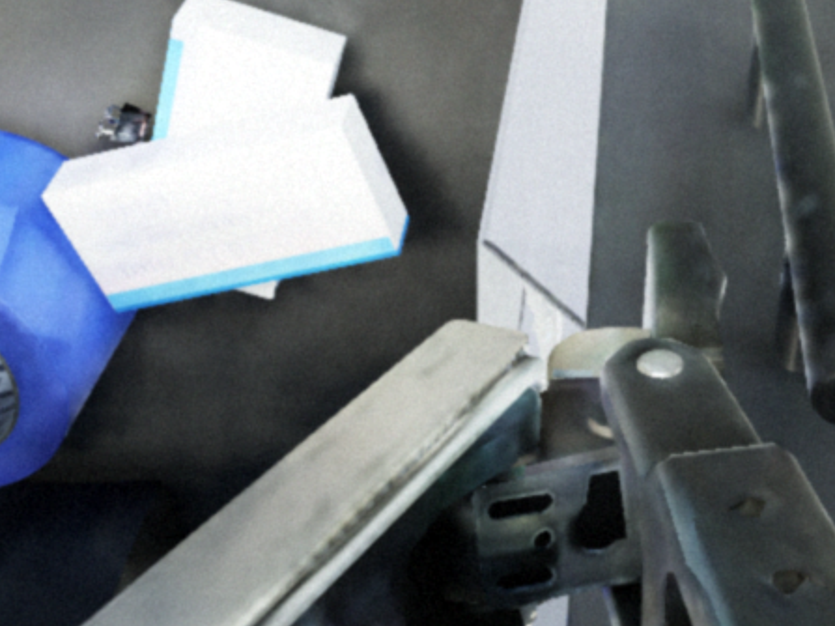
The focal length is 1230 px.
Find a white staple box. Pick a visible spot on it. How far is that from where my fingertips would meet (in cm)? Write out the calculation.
Where the fingertips would meet: pixel (818, 286), depth ~ 16.9 cm
White staple box: pixel (146, 243), depth ~ 42.7 cm
Forward = object depth - fingertip depth = 42.7 - 16.9 = 25.8 cm
Right of the fingertips ~ -18.6 cm
Down from the fingertips ~ 1.5 cm
Total distance = sqrt(forward**2 + right**2 + down**2) = sqrt(25.8**2 + (-18.6)**2 + 1.5**2) = 31.8 cm
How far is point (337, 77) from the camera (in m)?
0.436
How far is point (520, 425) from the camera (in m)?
0.115
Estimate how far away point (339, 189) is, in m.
0.410
